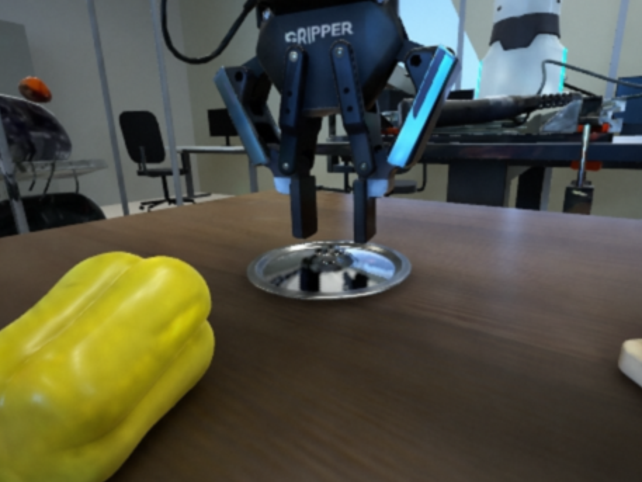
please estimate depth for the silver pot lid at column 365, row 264 roughly 217 mm
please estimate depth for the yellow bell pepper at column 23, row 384 roughly 75 mm
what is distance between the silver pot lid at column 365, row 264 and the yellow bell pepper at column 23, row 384 roughly 166 mm
